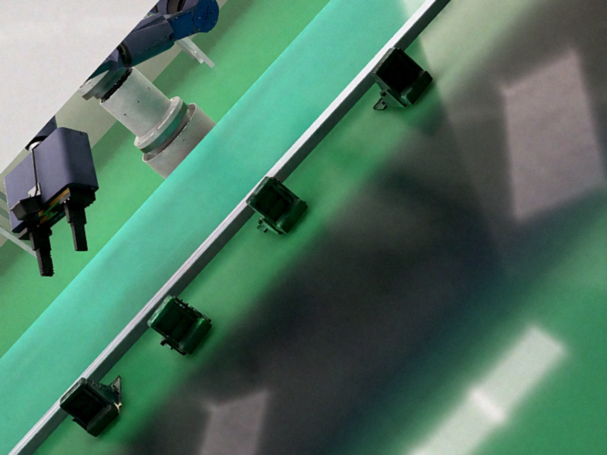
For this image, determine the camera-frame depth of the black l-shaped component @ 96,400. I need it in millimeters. About 768mm.
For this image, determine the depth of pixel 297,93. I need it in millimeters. About 1040mm.
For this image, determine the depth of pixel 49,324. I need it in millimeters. About 1170mm.
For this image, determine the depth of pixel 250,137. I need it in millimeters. About 1062mm.
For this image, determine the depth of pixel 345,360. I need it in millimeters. About 547mm.
